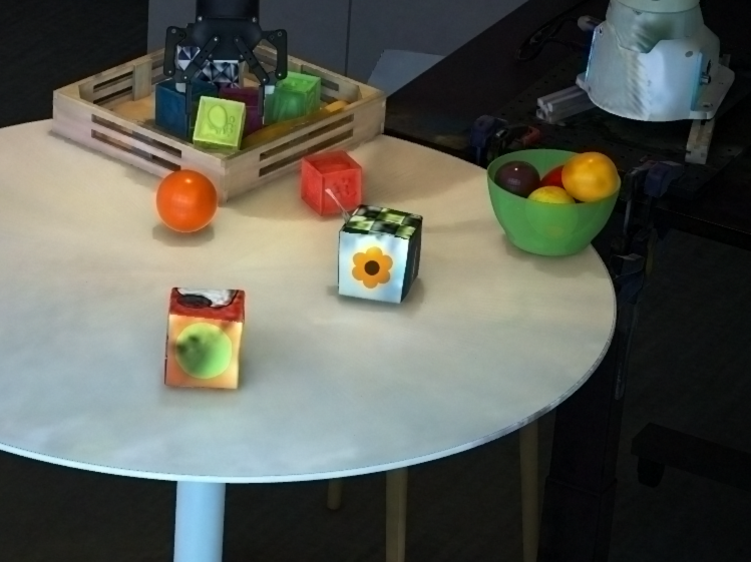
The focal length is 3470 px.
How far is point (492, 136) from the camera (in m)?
4.314
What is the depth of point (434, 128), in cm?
439.4
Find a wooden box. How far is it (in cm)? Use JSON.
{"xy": [114, 118], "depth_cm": 416.1}
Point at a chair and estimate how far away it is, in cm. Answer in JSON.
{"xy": [528, 545], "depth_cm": 535.0}
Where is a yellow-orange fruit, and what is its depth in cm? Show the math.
Pixel: (586, 185)
Opposite edges: (563, 185), (615, 168)
Span in pixels = √((615 - 563)² + (185 - 168)²) = 55 px
True span ≈ 6.2 cm
Depth = focal length × true span / span in pixels = 3470 × 6.2 / 55 = 391.2 cm
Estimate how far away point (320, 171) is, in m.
4.049
